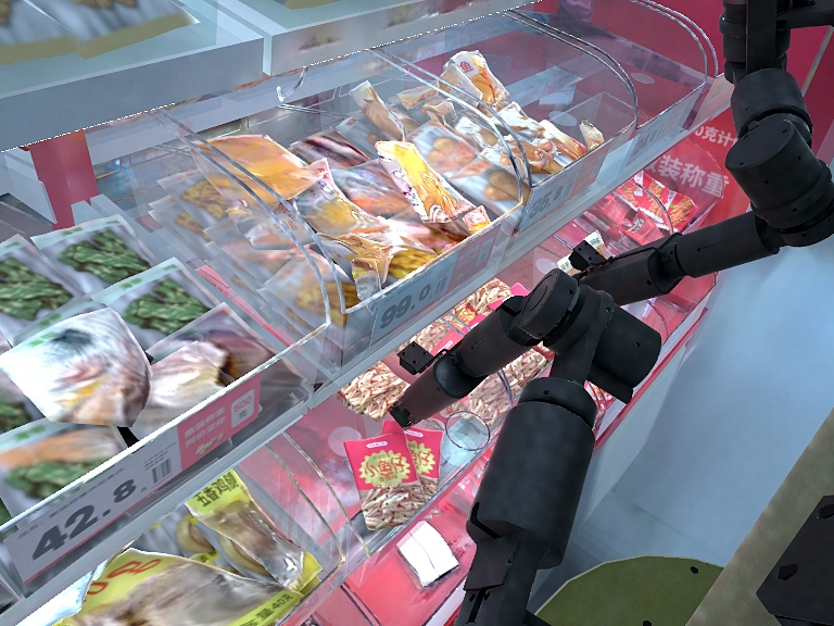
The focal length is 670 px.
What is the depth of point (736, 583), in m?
0.621
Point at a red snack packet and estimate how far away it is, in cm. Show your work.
Location: (388, 453)
Endpoints: (356, 487), (416, 470)
Span in pixels = √((416 - 356)² + (487 - 470)²) = 62 px
True span ≈ 7.5 cm
Distance = focal length · true span / span in pixels = 670 · 7.5 / 62 = 81.0 cm
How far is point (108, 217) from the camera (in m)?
0.591
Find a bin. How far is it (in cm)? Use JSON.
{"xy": [551, 86], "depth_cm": 82.2}
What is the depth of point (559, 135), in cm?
80.8
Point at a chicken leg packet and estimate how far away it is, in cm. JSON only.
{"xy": [231, 514], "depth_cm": 63.0}
